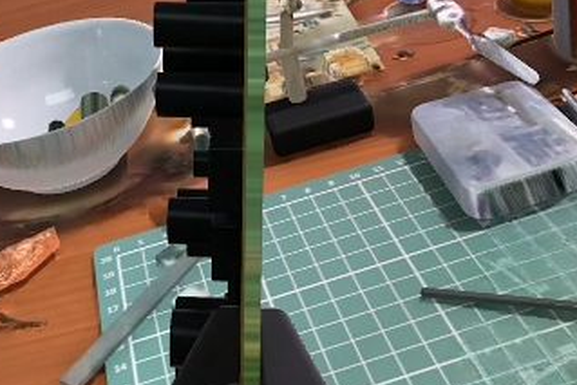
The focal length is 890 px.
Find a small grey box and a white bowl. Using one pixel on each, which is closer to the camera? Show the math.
Small grey box: pixel (474, 154), depth ≈ 32.5 cm
White bowl: pixel (8, 118), depth ≈ 43.8 cm
Comparison: 32.5 < 43.8
Closer: small grey box
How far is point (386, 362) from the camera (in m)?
0.27
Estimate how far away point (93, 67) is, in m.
0.45
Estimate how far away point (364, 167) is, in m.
0.36
